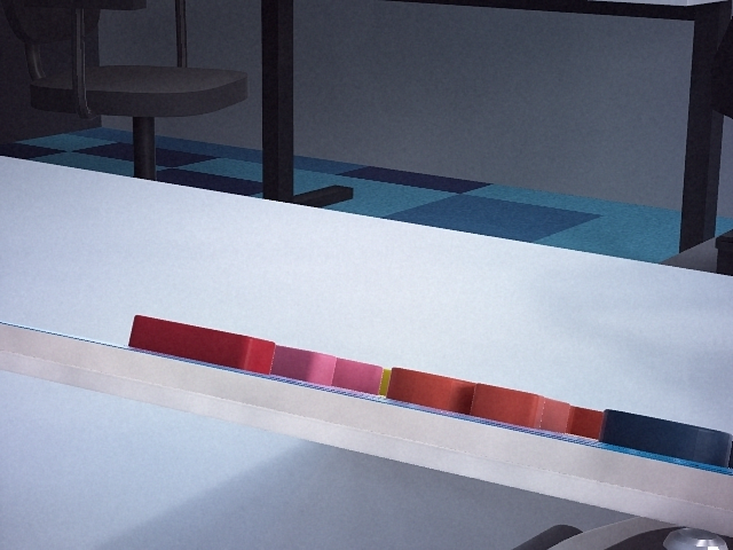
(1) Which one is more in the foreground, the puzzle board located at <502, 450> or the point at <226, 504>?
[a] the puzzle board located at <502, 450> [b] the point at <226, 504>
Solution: a
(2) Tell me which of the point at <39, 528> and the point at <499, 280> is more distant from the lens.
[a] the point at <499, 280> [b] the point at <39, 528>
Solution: a
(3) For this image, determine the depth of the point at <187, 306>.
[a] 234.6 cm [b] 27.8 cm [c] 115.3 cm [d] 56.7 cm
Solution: d
